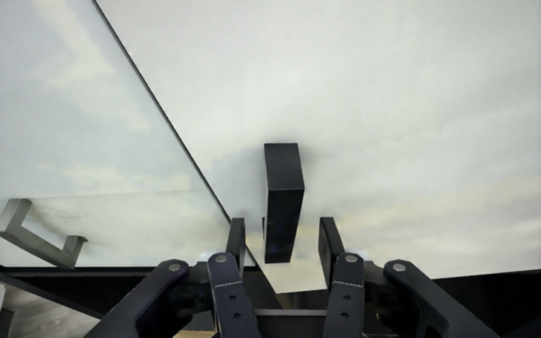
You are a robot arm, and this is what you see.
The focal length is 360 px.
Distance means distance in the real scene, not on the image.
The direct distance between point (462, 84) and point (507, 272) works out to 30 cm.
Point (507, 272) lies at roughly 35 cm from the camera.
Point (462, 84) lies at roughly 15 cm from the camera.
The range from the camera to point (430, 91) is 15 cm.
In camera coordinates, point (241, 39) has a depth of 13 cm.
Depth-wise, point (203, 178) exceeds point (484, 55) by 11 cm.
